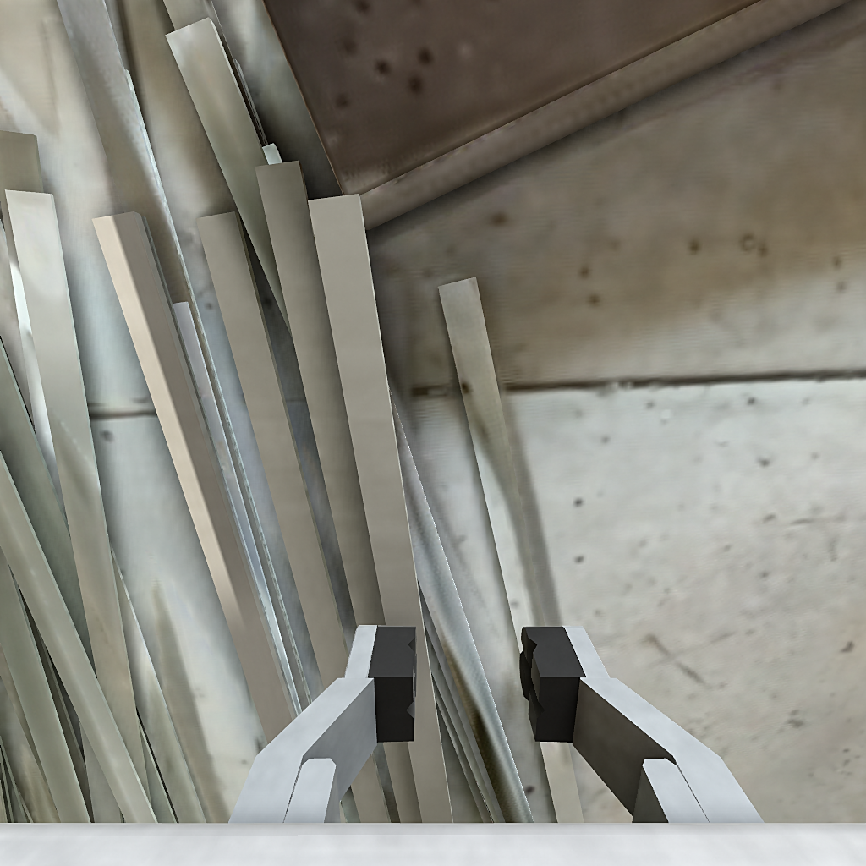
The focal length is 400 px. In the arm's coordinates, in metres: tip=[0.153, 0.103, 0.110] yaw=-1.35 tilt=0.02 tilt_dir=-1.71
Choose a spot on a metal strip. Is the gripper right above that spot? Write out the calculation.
Metal strip: at (234, 592)
Spot straight below the gripper: (455, 546)
Gap right in the picture ≈ -0.077 m
Gap up in the picture ≈ -0.008 m
Picture right, in the arm's axes = (cos(yaw), sin(yaw)) = (cos(-1.35), sin(-1.35)) = (0.219, -0.976)
Picture up, in the arm's axes = (-sin(yaw), cos(yaw)) = (0.976, 0.219)
Move = gap right × picture right + gap up × picture up = -0.077 × (0.219, -0.976) + (-0.008) × (0.976, 0.219) = (-0.025, 0.073) m
Target = tip + move = (0.153, 0.103) + (-0.025, 0.073) = (0.128, 0.176) m
Length of the move = √((-0.025)² + 0.073²) = 0.077 m
Lined up (within 0.02 m)? 0.077 ≥ 0.02, so no
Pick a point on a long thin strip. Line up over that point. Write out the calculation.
Long thin strip: at (120, 765)
Spot straight below the gripper: (455, 546)
Gap right in the picture ≈ -0.132 m
Gap up in the picture ≈ -0.088 m
Picture right, in the arm's axes = (cos(yaw), sin(yaw)) = (cos(-1.35), sin(-1.35)) = (0.219, -0.976)
Picture up, in the arm's axes = (-sin(yaw), cos(yaw)) = (0.976, 0.219)
Move = gap right × picture right + gap up × picture up = -0.132 × (0.219, -0.976) + (-0.088) × (0.976, 0.219) = (-0.115, 0.110) m
Target = tip + move = (0.153, 0.103) + (-0.115, 0.110) = (0.038, 0.213) m
Length of the move = √((-0.115)² + 0.110²) = 0.159 m
Lined up already (within 0.02 m)? 0.159 ≥ 0.02, so no
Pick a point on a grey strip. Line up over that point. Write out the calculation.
Grey strip: at (507, 524)
Spot straight below the gripper: (455, 546)
Gap right in the picture ≈ 0.018 m
Gap up in the picture ≈ 0.011 m
Picture right, in the arm's axes = (cos(yaw), sin(yaw)) = (cos(-1.35), sin(-1.35)) = (0.219, -0.976)
Picture up, in the arm's axes = (-sin(yaw), cos(yaw)) = (0.976, 0.219)
Move = gap right × picture right + gap up × picture up = 0.018 × (0.219, -0.976) + 0.011 × (0.976, 0.219) = (0.015, -0.015) m
Target = tip + move = (0.153, 0.103) + (0.015, -0.015) = (0.168, 0.088) m
Length of the move = √(0.015² + (-0.015)²) = 0.021 m
Lined up already (within 0.02 m)? 0.021 ≥ 0.02, so no
